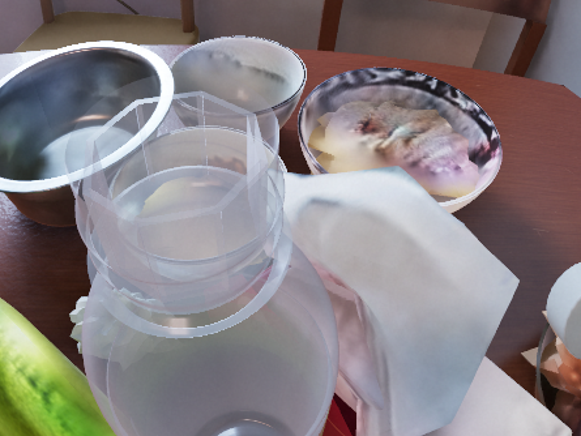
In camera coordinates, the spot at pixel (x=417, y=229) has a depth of 7.0 in.
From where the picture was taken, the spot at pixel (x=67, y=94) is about 16.4 in away.
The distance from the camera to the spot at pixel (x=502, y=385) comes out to 8.3 in.
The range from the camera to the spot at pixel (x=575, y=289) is 9.1 in.
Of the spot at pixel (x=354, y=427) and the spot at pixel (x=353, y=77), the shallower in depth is the spot at pixel (x=354, y=427).
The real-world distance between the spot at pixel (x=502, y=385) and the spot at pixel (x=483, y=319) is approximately 2.5 in.
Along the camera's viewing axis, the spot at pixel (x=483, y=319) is 6.8 in out.
